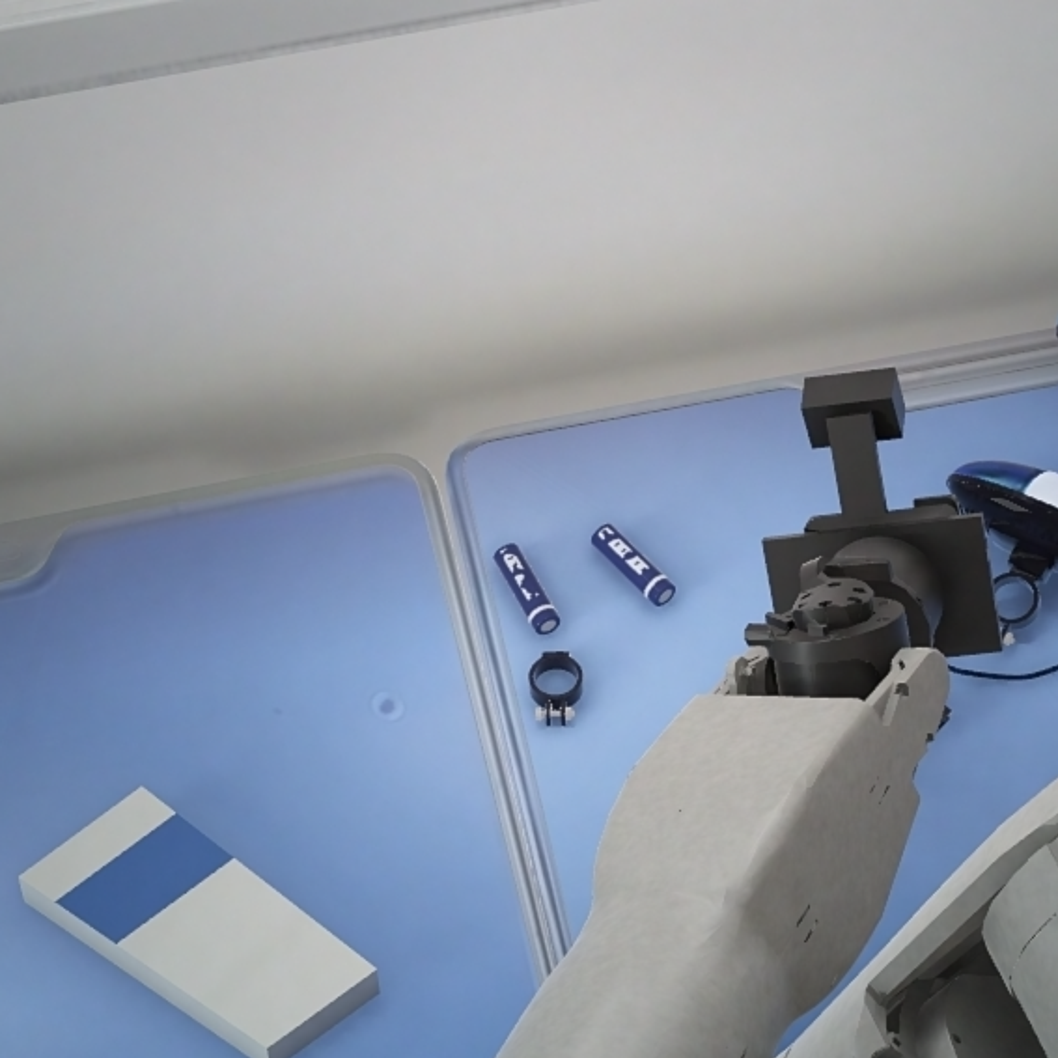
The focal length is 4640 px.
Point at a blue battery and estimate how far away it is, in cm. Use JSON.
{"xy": [661, 590], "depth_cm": 225.0}
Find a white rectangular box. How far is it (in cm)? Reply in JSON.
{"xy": [241, 941], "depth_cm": 212.7}
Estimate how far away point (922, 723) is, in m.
1.97
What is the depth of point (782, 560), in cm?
212.4
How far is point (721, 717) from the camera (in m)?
1.96
